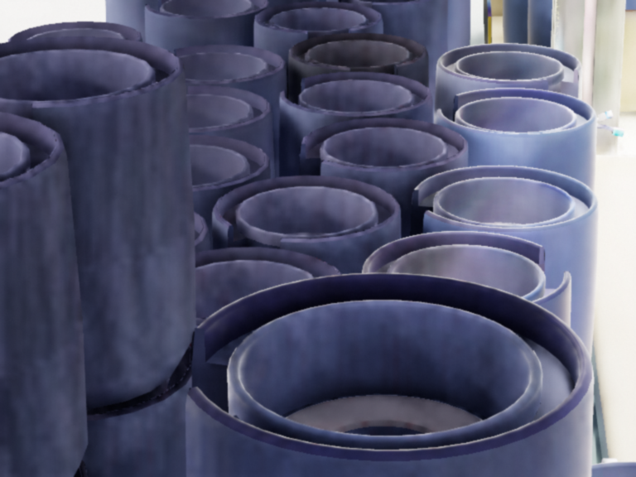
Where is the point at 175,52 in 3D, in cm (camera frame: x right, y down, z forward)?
(-9.1, -11.8, 100.6)

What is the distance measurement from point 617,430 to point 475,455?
44.6 centimetres

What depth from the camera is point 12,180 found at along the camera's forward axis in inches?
17.34

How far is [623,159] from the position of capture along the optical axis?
1.08 metres

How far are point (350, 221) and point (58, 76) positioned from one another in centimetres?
22.4

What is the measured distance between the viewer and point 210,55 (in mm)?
1005

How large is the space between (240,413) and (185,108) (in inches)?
9.33

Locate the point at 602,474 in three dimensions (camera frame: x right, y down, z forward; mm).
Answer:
(89, 74, 495)

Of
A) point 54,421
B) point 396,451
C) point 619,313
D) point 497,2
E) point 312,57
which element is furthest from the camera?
point 497,2

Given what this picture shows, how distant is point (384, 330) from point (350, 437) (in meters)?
0.06

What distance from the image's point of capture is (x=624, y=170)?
1059mm

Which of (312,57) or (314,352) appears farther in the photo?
(312,57)

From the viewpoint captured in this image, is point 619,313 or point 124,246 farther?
point 619,313

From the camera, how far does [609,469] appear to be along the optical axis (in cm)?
49.5

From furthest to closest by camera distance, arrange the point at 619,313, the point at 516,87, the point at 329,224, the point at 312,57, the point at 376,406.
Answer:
the point at 312,57, the point at 516,87, the point at 619,313, the point at 329,224, the point at 376,406

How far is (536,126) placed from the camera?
0.91 meters

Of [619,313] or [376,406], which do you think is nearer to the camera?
[376,406]

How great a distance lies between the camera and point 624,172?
1055mm

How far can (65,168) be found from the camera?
0.47 meters

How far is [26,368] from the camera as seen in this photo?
0.46 meters

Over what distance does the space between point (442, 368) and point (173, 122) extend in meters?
0.20

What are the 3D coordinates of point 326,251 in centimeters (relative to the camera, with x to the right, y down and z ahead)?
(0.4, 0.6, 70.2)

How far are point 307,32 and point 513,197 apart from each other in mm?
301
